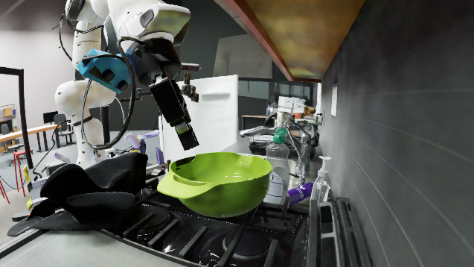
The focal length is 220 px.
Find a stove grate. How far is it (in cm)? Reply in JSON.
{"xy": [248, 221], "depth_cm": 36.9}
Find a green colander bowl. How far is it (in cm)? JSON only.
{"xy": [225, 184], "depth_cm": 30.6}
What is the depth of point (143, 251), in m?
0.293
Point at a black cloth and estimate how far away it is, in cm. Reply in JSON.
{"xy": [107, 183], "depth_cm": 35.0}
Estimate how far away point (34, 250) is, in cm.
25.0
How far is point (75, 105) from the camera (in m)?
0.608
